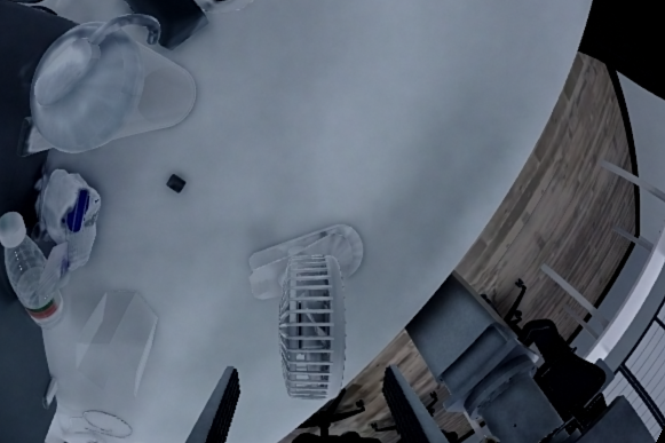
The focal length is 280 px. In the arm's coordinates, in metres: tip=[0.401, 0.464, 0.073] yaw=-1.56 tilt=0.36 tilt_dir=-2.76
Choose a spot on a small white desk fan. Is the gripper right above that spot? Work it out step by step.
Small white desk fan: pixel (318, 317)
Going straight down, the gripper lands at: (310, 364)
Offset right in the image ≈ 0.015 m
Offset up in the image ≈ -0.001 m
Image right, in the arm's axes = (cos(yaw), sin(yaw)) = (cos(-1.56), sin(-1.56)) = (0.011, -1.000)
Image up, in the arm's axes = (-sin(yaw), cos(yaw)) = (1.000, 0.011)
Move = offset right × image right + offset up × image up = 0.015 × (0.011, -1.000) + (-0.001) × (1.000, 0.011) = (-0.001, -0.015) m
New position = tip + move = (0.401, 0.464) + (-0.001, -0.015) = (0.400, 0.449) m
Length of the move = √((-0.001)² + (-0.015)²) = 0.015 m
Lined up (within 0.02 m)? 0.015 < 0.02, so yes
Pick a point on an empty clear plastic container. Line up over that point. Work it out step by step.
Empty clear plastic container: pixel (105, 343)
Going straight down, the gripper lands at: (310, 364)
Offset right in the image ≈ -0.217 m
Offset up in the image ≈ -0.050 m, ignoring height (the point only appears above the landing spot because of the viewpoint)
Image right, in the arm's axes = (cos(yaw), sin(yaw)) = (cos(-1.56), sin(-1.56)) = (0.011, -1.000)
Image up, in the arm's axes = (-sin(yaw), cos(yaw)) = (1.000, 0.011)
Move = offset right × image right + offset up × image up = -0.217 × (0.011, -1.000) + (-0.050) × (1.000, 0.011) = (-0.052, 0.216) m
New position = tip + move = (0.401, 0.464) + (-0.052, 0.216) = (0.349, 0.680) m
Length of the move = √((-0.052)² + 0.216²) = 0.222 m
Lined up already (within 0.02 m)? 0.222 ≥ 0.02, so no
